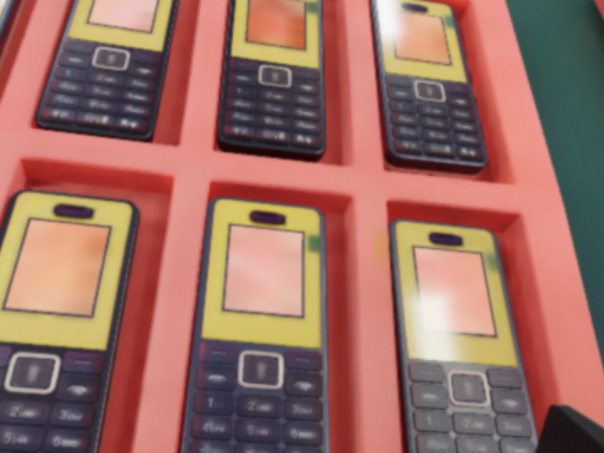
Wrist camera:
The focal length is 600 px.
Compare the depth of the spot at x=24, y=94 and the spot at x=103, y=277; which is closer to the camera?
Answer: the spot at x=103, y=277
please estimate depth for the spot at x=153, y=398
Answer: ~194 millimetres
Say the depth of the spot at x=40, y=427.
Answer: ~183 millimetres
Based on this photo, what's the distance between the spot at x=376, y=259 and the spot at x=103, y=277?
Answer: ~104 millimetres
Find how much deeper the spot at x=406, y=65 is than the spot at x=205, y=187 in this image.
Answer: ~62 millimetres
